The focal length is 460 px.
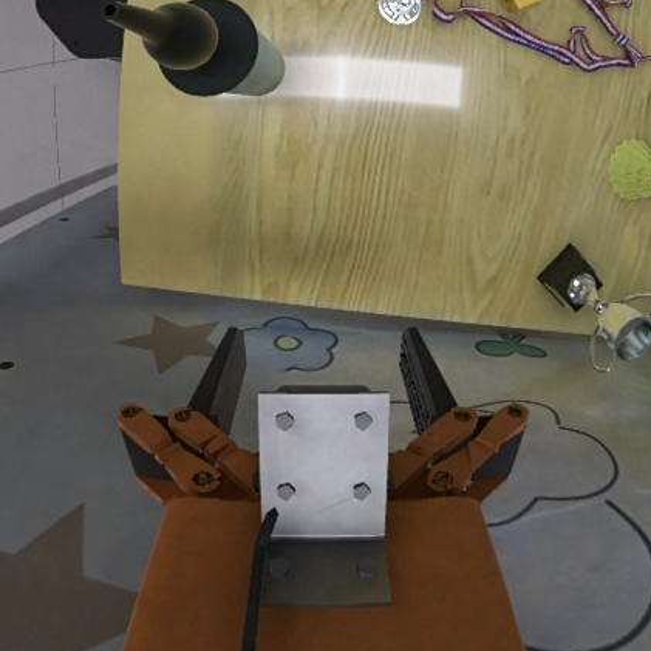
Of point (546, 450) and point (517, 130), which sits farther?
point (517, 130)

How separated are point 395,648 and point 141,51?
1.443 ft

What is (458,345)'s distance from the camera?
1.508ft

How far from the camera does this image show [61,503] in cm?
18.3

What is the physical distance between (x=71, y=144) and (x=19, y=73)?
285mm

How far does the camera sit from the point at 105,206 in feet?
2.421

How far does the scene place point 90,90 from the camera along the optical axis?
0.986m

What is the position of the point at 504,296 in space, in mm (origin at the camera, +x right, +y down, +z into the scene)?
(184, -28, 446)

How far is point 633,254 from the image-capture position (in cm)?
42.1

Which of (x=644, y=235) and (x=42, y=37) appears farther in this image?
(x=42, y=37)

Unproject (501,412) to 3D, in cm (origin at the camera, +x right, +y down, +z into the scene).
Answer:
(5.9, 3.0, 14.6)

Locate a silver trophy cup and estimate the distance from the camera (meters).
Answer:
(571, 274), 0.396 meters

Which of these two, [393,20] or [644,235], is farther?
[644,235]

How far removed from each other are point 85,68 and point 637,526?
1346 mm

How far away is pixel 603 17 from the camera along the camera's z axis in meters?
0.300

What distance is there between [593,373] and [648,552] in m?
0.279

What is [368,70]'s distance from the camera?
0.347 meters

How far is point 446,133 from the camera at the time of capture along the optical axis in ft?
1.219
